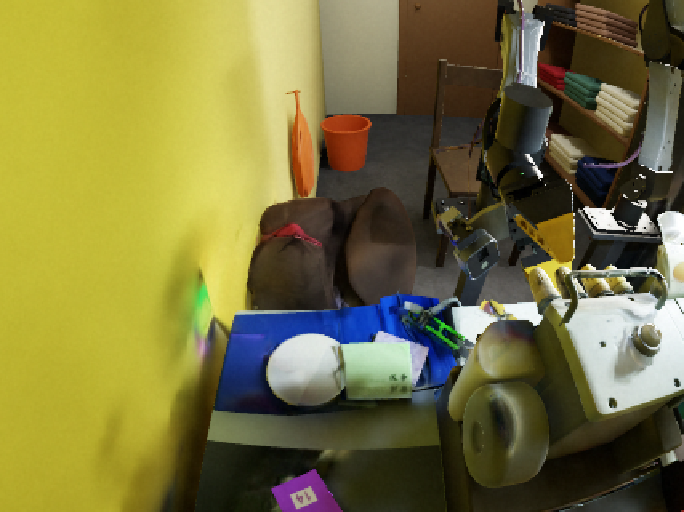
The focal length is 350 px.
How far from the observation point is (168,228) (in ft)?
1.21

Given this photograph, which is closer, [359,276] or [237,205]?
[237,205]

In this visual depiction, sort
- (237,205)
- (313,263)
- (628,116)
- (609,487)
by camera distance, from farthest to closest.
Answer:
(628,116) → (313,263) → (237,205) → (609,487)

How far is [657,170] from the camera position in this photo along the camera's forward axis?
0.43 metres

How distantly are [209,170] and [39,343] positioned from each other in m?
0.37

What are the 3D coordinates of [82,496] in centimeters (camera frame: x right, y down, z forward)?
(-20.1, 18.8, 17.1)

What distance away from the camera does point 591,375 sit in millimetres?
170

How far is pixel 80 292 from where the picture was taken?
0.22 m

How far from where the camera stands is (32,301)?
16.5cm

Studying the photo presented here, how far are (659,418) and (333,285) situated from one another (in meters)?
0.64

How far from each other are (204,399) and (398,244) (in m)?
0.47

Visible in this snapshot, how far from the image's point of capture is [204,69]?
435mm

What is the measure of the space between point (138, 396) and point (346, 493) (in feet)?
0.75

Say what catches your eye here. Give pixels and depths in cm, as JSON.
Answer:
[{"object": "blue rectangular slab", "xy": [236, 397], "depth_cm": 37.1}, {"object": "rounded sewing machine cover", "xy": [516, 456], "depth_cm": 18.1}, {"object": "green paper sheet", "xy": [385, 362], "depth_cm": 38.6}, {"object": "white disc", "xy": [293, 362], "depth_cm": 39.8}]

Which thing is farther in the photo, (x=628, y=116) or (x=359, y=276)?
(x=628, y=116)

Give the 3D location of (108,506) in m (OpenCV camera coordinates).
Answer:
(-0.200, 0.215, 0.196)

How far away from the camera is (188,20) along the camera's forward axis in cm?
36.1

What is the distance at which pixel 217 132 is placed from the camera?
1.661 feet
